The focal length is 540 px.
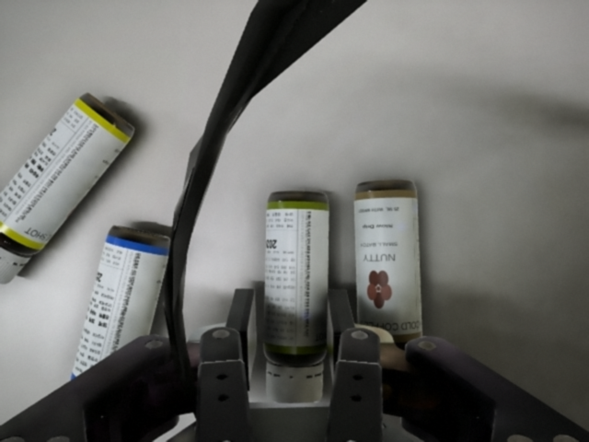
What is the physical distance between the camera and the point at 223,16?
223mm

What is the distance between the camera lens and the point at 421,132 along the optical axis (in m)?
0.221

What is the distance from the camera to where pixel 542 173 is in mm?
221

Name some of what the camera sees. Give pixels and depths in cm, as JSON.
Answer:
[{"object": "white vial", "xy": [307, 298], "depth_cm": 19.5}]

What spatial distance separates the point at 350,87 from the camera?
0.222 meters

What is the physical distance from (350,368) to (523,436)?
4.1 centimetres

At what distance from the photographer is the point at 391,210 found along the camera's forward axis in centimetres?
19.6

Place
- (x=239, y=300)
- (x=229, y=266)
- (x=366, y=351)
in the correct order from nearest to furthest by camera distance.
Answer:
1. (x=366, y=351)
2. (x=239, y=300)
3. (x=229, y=266)

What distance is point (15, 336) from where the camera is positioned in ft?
0.712

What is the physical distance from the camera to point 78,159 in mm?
198

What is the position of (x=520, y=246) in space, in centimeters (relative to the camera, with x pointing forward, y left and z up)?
(22.0, -9.3, -1.0)

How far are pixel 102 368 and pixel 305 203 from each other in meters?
0.089

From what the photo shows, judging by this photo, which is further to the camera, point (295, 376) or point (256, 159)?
point (256, 159)

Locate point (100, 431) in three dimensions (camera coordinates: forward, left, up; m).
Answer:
(0.139, 0.050, -0.055)

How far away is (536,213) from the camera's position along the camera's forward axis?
0.220 meters

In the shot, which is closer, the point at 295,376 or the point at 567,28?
the point at 295,376

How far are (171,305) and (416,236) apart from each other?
0.117m
